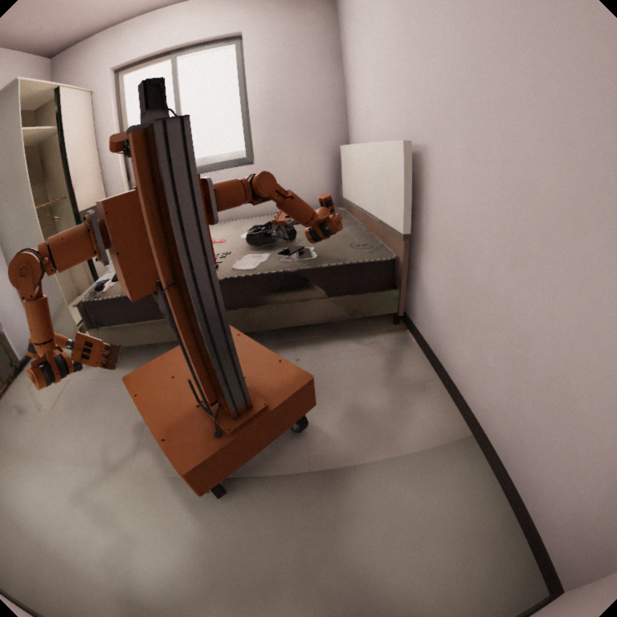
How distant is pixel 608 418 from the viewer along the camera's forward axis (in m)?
0.40

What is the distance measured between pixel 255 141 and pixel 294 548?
2929mm

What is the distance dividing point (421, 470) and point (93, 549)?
4.396 feet

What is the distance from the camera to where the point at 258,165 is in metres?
2.53

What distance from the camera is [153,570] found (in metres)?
0.62

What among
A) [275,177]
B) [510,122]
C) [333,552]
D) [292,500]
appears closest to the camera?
[510,122]

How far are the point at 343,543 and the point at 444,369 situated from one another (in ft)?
3.08

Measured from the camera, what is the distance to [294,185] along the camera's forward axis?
2.67 metres

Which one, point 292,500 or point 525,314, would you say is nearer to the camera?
point 525,314

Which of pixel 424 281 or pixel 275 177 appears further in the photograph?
pixel 275 177

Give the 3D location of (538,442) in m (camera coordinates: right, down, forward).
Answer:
(0.727, 0.422, 0.652)

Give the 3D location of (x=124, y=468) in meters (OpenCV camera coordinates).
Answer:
(-0.820, 0.716, 0.987)

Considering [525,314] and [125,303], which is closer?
[525,314]

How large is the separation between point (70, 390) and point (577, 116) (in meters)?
2.62

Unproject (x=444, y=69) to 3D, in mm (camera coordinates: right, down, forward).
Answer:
(552, -969, 811)

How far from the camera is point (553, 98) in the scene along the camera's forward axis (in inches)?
16.30

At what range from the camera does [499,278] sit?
2.792 ft

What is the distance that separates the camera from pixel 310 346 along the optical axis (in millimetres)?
1694

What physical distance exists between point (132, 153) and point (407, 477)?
4.312ft

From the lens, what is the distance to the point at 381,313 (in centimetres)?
171.5

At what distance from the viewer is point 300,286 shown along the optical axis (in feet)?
5.17

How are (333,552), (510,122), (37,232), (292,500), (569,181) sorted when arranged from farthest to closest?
(37,232)
(292,500)
(333,552)
(510,122)
(569,181)

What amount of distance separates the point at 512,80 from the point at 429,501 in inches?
55.55
